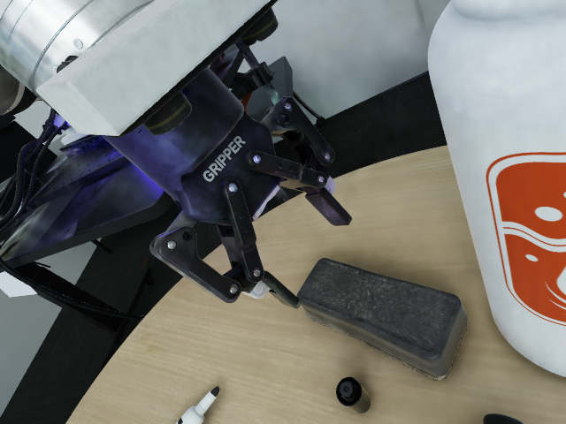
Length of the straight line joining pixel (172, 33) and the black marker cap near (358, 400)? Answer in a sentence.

Taking depth into account, pixel (172, 33) and the black marker cap near (358, 400) are 9.0 in apart.

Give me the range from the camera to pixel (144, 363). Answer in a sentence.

Pixel (144, 363) appears at a camera distance of 14.8 in.

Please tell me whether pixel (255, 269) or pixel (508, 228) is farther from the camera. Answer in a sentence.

Of pixel (255, 269) and pixel (508, 228), the more remote from the camera is pixel (255, 269).

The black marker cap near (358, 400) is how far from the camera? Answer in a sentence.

From the lens, the black marker cap near (358, 400) is about 8.7 in away.

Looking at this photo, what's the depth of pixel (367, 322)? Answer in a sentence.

In this image, the depth of pixel (367, 322) is roughly 9.7 in.

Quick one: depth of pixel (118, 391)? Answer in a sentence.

Seen from the camera, pixel (118, 391) lies at a depth of 14.5 in.

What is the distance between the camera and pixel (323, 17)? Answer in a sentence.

The image puts pixel (323, 17) at a depth of 62.7 in.

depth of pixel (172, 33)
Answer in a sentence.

The depth of pixel (172, 33) is 4.4 in.

